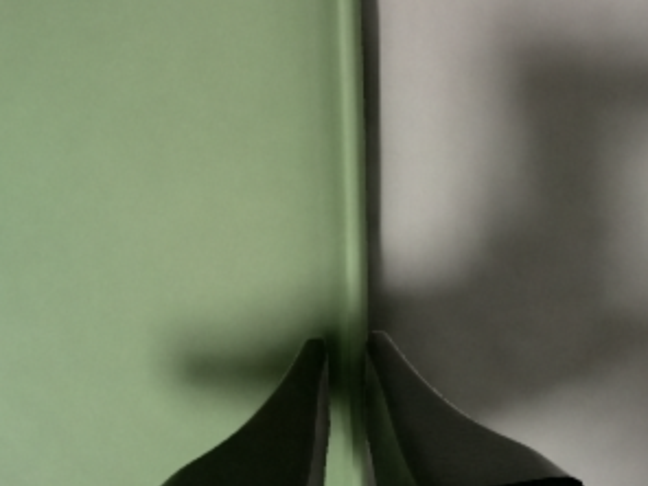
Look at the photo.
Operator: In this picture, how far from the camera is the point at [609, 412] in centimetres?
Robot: 13.4
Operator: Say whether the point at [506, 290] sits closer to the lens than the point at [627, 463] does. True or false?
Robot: true
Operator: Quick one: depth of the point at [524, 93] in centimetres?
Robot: 9.8
